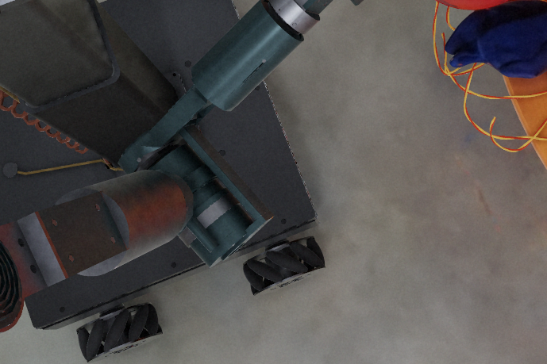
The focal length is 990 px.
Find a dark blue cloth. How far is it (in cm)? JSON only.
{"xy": [525, 25], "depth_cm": 136.2}
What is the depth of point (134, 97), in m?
1.43
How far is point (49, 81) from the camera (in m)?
1.27
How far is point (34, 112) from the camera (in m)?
1.33
